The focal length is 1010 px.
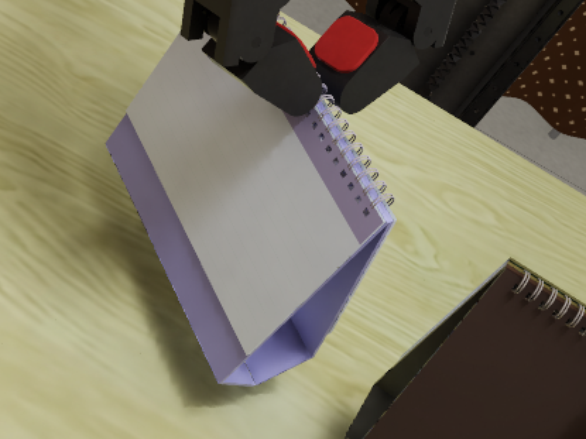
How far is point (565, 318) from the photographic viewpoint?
1.806 feet

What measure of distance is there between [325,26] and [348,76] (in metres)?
1.813

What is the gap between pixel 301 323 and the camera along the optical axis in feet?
2.152

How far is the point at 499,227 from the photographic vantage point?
0.913 m

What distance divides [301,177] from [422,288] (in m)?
0.290

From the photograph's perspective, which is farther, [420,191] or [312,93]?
[420,191]

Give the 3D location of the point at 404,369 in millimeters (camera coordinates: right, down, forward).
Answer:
(71, 95, 650)

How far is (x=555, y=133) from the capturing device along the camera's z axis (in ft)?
8.023

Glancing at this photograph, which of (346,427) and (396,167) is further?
(396,167)

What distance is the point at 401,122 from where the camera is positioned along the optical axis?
0.945 m

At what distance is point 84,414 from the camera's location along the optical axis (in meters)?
0.615

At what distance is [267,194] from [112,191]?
0.196m

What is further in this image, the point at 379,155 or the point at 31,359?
the point at 379,155

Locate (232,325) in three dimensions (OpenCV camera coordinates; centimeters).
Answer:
(-3.6, 6.3, 60.3)

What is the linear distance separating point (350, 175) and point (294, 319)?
0.526ft

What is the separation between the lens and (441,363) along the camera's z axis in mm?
579

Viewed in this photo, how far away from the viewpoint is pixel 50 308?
2.132ft

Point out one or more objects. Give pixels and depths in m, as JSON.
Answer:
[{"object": "purple desk calendar", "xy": [273, 243], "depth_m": 0.576}]
